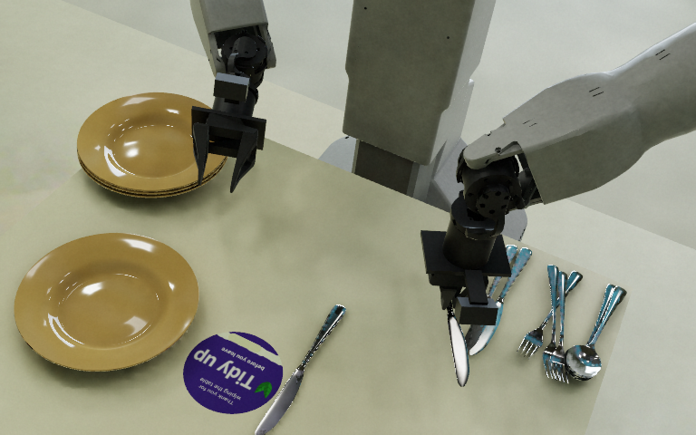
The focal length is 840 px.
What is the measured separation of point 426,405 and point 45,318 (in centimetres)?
47.9

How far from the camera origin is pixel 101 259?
3.648 ft

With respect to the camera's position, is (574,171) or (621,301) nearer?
(574,171)

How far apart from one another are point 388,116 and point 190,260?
42.6cm

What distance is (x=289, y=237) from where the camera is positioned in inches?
47.32

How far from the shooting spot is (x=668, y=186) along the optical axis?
8.364ft

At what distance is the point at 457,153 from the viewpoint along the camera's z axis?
70.32 inches

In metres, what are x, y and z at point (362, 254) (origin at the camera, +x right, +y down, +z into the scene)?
(0.021, 0.052, 1.195)

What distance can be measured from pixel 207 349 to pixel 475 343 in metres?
0.343

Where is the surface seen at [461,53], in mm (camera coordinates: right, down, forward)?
(169, -245, 1250)

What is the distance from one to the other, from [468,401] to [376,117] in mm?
539

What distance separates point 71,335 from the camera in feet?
3.396

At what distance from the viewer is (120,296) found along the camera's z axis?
1085 millimetres

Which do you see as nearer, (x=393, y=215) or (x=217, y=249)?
(x=217, y=249)

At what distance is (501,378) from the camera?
1066 millimetres

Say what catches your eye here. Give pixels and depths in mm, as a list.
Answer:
- tan plate [85, 292]: 1085 mm
- silver fork [535, 337]: 1111 mm
- utensil [602, 313]: 1149 mm
- silver knife [458, 357]: 1017 mm

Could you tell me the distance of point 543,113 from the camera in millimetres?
887

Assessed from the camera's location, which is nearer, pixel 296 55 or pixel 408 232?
pixel 408 232
